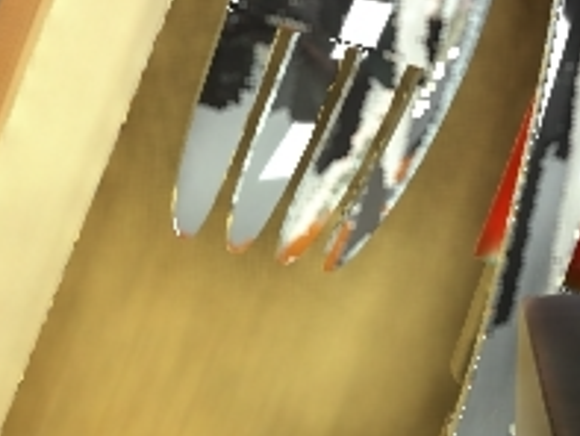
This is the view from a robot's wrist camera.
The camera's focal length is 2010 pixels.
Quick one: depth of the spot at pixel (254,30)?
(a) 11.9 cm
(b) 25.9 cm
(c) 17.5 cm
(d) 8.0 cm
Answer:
(c) 17.5 cm
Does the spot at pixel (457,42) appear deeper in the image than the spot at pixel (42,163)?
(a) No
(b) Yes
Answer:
(b) Yes
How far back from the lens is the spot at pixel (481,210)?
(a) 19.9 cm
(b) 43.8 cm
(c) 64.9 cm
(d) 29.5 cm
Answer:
(a) 19.9 cm
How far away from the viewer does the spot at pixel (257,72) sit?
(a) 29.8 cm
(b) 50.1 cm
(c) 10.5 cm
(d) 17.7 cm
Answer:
(d) 17.7 cm
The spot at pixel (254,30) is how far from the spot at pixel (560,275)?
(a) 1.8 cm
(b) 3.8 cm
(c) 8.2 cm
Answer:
(b) 3.8 cm
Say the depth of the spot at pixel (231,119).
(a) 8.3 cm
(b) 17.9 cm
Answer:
(b) 17.9 cm
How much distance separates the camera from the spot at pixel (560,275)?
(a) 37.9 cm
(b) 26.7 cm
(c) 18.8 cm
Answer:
(c) 18.8 cm
